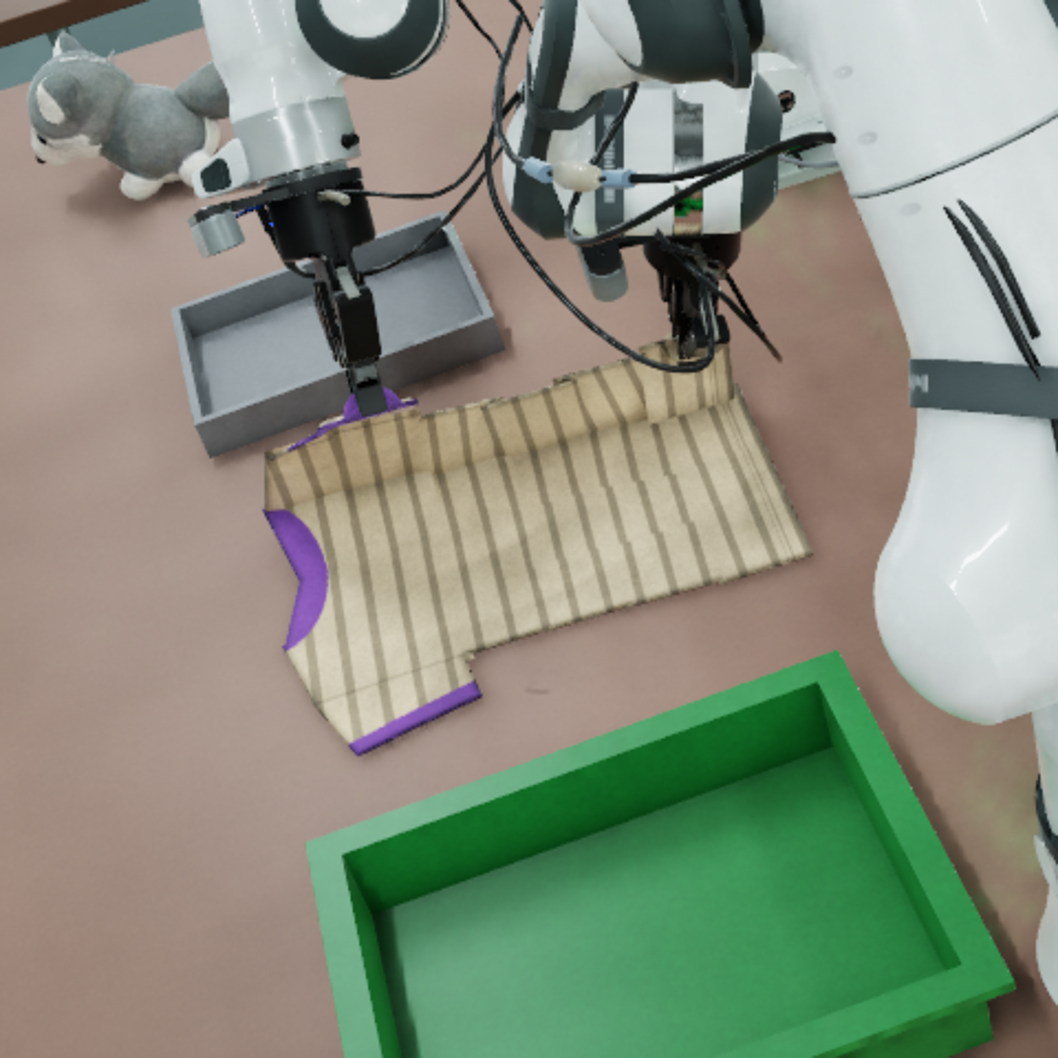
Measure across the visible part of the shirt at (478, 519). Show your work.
Real size ≈ 40.3 cm
Endpoints: (295, 601), (746, 401)
Apparent size = √((746 - 295)² + (601 - 401)²) = 493 px
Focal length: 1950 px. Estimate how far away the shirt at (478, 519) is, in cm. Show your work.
Distance from the camera = focal length × real size / apparent size = 1950 × 40.3 / 493 = 159.4 cm
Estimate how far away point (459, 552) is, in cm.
156.3
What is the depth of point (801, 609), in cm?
143.2
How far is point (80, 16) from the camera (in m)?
2.656
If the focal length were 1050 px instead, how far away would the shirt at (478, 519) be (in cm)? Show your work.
Distance from the camera = focal length × real size / apparent size = 1050 × 40.3 / 493 = 85.8 cm
